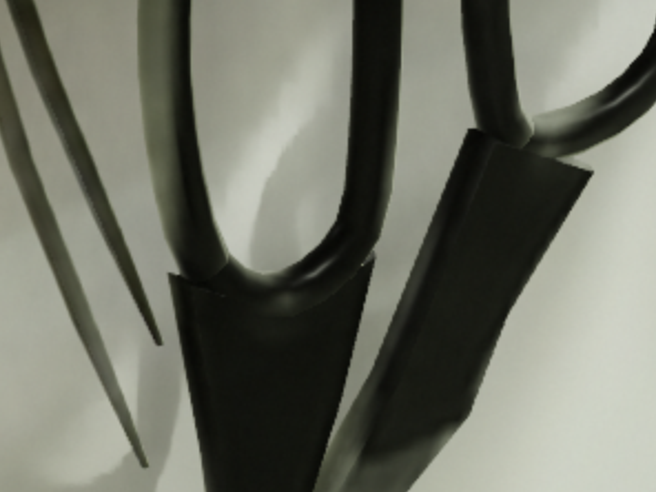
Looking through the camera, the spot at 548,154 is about 50.4 centimetres away.
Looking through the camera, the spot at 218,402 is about 47.9 centimetres away.
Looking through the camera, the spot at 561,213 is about 51.1 centimetres away.
